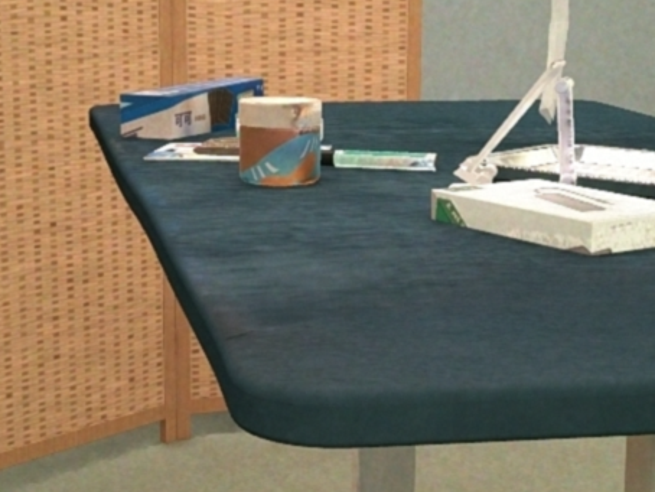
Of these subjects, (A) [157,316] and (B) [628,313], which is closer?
(B) [628,313]

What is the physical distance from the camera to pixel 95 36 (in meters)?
2.558

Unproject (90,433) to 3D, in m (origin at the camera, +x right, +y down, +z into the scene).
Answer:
(-0.433, 0.342, 2.664)

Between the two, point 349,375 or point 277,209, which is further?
point 277,209

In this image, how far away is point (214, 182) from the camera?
129.2 cm

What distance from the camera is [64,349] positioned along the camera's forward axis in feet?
8.516

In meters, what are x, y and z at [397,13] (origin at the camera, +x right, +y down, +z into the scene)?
(0.136, -0.451, 2.831)

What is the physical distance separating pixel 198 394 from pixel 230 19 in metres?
0.725

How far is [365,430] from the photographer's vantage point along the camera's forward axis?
66.4 centimetres

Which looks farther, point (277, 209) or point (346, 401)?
point (277, 209)

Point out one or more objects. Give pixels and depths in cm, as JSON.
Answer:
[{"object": "blue cookie box", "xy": [176, 117], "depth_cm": 161.2}, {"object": "silver tray", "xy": [648, 182], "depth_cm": 120.1}, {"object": "brown jar", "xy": [284, 153], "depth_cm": 126.5}, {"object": "white sheet", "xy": [557, 26], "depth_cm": 151.4}, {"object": "white phone stand", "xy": [469, 169], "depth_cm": 120.1}]

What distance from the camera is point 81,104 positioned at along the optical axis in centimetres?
255.3

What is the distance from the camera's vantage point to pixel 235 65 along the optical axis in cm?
274.3

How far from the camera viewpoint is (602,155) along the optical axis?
1.422m

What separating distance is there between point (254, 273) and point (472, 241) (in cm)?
18.4

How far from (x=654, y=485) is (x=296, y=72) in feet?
6.396

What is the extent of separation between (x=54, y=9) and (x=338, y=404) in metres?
1.939

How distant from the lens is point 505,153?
1.380 m
